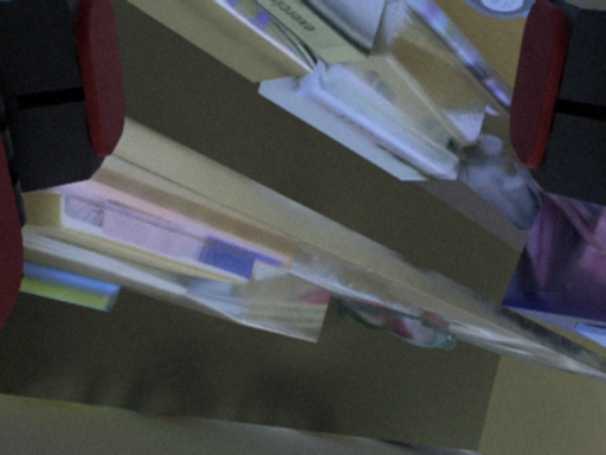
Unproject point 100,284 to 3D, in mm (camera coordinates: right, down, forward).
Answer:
(-157, 44, 489)

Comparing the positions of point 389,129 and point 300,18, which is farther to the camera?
point 389,129

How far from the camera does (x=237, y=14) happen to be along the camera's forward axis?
0.448 meters

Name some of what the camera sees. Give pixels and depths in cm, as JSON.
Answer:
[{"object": "beige notebooks", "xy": [259, 42], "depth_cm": 47.9}, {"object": "stationery pack", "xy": [348, 115], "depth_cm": 56.1}]

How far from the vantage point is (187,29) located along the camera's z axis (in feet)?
1.621

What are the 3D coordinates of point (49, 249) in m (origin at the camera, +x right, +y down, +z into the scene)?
(-0.161, 0.014, 0.403)

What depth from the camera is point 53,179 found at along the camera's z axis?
134mm

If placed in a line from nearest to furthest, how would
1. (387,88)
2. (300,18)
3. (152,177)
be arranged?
(152,177)
(300,18)
(387,88)

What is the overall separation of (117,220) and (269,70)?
0.752 feet

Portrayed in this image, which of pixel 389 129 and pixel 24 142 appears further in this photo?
pixel 389 129

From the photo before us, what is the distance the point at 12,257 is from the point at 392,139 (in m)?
0.520

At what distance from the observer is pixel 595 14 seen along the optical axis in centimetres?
11.9

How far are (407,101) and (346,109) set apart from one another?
7.7 centimetres

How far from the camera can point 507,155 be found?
73.4 centimetres

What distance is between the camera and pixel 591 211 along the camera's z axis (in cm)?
60.7

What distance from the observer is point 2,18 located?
0.385 feet

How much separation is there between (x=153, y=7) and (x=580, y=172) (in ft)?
1.349

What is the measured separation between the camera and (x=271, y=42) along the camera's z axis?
0.474 metres
